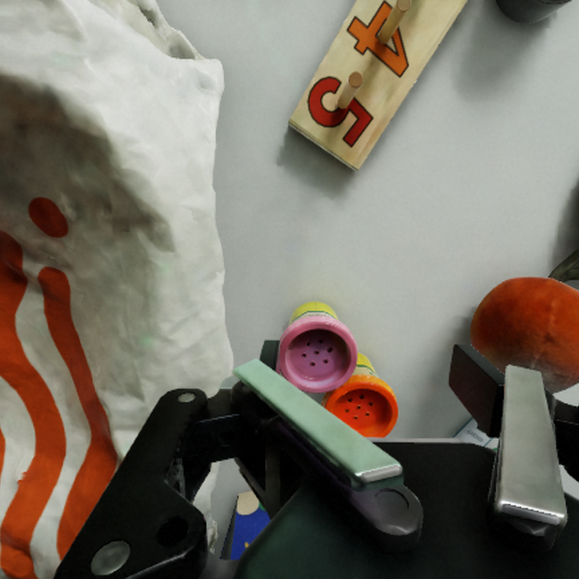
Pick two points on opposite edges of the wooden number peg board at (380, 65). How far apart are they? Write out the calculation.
True size ≈ 5.3 cm
Opposite edges: (336, 37), (412, 86)
Apparent size = sqrt((412 - 336)^2 + (86 - 37)^2) = 90 px
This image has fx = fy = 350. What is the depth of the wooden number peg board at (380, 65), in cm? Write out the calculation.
Depth = focal length * true size / apparent size = 350 * 5.3 / 90 = 20.6 cm
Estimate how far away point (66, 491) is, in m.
0.21
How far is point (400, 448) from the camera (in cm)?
8.9
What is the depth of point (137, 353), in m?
0.18
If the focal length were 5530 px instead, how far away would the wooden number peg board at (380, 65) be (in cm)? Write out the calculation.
Depth = focal length * true size / apparent size = 5530 * 5.3 / 90 = 325.7 cm
